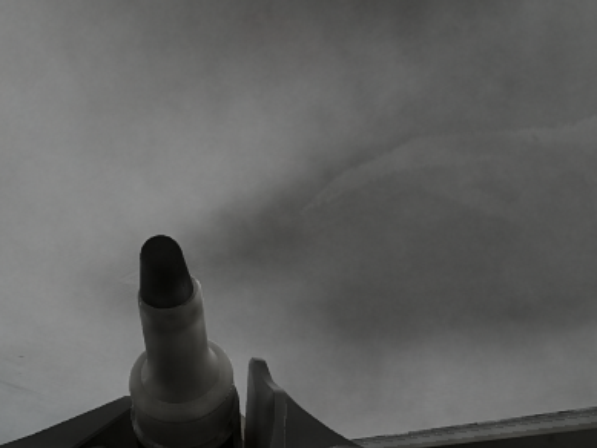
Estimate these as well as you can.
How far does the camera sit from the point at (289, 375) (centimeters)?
24.0
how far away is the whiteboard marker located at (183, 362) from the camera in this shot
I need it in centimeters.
6.7
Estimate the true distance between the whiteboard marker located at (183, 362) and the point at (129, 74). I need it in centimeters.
7.6
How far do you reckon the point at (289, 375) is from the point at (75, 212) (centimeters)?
11.7
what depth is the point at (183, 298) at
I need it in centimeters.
6.2
